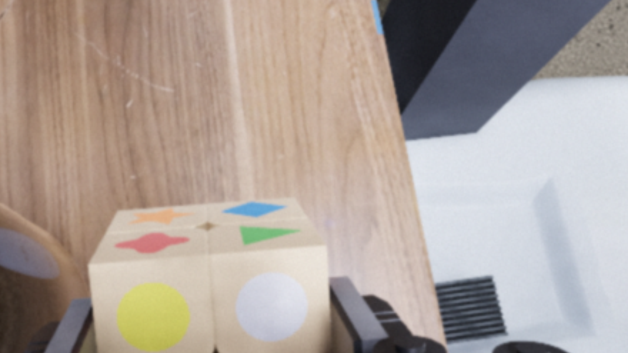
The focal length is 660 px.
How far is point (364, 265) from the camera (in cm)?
42.7
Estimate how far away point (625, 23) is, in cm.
145.0
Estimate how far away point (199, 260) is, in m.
0.135
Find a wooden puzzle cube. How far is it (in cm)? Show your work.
Position in the image: (216, 343)
Opposite edges: (97, 348), (330, 330)
Span in the image = √((330 − 97)² + (348 − 330)²) = 234 px
Real span ≈ 4.9 cm
Distance from the camera = focal length × real span ÷ span in the image = 660 × 4.9 ÷ 234 = 13.8 cm
